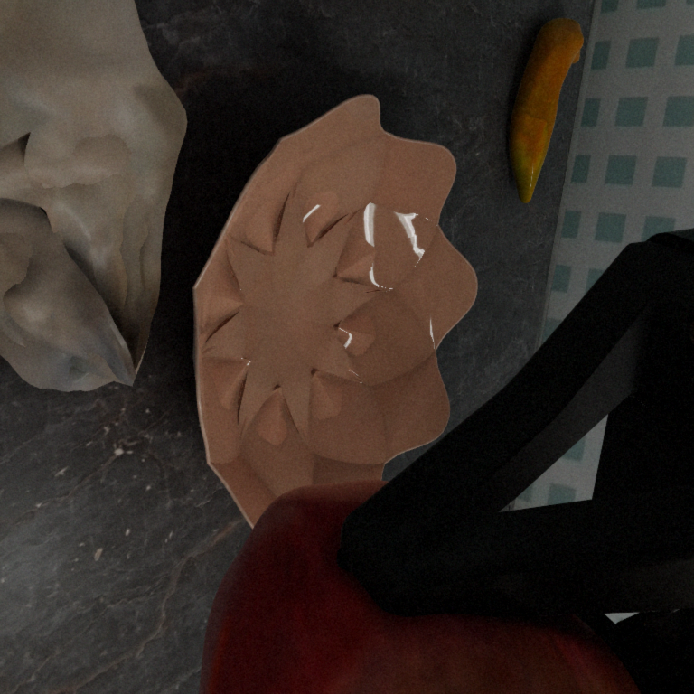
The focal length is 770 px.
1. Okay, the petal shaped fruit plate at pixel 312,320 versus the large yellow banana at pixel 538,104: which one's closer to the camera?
The nearer one is the petal shaped fruit plate.
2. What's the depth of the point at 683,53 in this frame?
It's roughly 77.4 centimetres from the lens.
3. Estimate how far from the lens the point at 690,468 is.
13.1 centimetres, roughly.
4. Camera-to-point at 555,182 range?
Roughly 78.2 centimetres from the viewpoint.
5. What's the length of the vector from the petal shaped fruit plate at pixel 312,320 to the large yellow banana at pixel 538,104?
31.0 centimetres or so.
